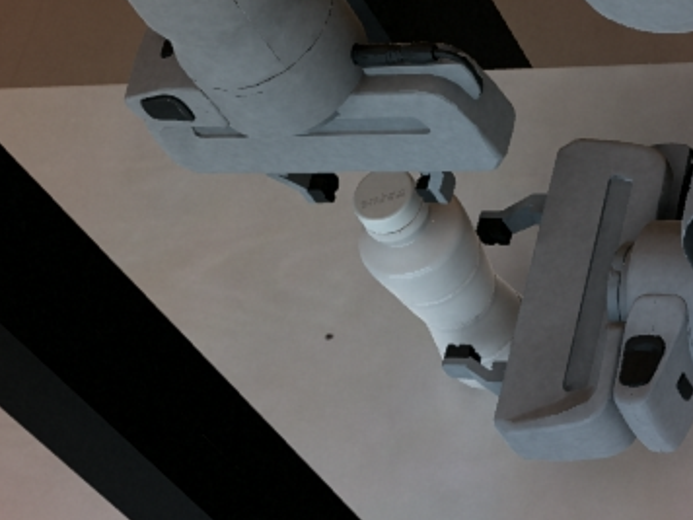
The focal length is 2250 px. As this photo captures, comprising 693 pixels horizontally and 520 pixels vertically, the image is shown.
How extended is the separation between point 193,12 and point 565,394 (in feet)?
1.112

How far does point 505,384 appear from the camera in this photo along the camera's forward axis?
129.4 cm

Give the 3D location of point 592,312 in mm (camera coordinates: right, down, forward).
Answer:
(142, 30, 1297)

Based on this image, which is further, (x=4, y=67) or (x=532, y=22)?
(x=4, y=67)

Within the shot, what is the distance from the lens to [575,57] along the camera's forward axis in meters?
2.439

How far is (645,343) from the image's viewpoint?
4.096 feet

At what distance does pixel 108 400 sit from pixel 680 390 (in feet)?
1.625

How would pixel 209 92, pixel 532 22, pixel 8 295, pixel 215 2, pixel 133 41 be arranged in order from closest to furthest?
pixel 8 295
pixel 215 2
pixel 209 92
pixel 532 22
pixel 133 41

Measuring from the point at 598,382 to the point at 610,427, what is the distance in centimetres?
2.7

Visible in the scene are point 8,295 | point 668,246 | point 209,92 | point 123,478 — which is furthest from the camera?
point 668,246

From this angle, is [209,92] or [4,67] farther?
[4,67]

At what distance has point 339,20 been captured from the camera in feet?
3.732

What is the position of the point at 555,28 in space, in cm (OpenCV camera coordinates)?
(23.0, -25.5, 247.2)

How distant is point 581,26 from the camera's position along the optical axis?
245.8cm

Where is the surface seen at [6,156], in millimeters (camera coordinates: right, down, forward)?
(-119, -36, 790)

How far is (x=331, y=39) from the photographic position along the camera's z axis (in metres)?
1.132

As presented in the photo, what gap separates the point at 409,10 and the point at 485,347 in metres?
0.500

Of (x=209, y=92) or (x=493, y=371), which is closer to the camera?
(x=209, y=92)

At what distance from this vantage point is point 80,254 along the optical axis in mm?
829

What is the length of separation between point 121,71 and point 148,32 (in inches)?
60.08

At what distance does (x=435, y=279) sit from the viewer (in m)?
1.294

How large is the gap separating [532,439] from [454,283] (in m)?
0.102

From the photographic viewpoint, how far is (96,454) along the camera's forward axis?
0.884 meters
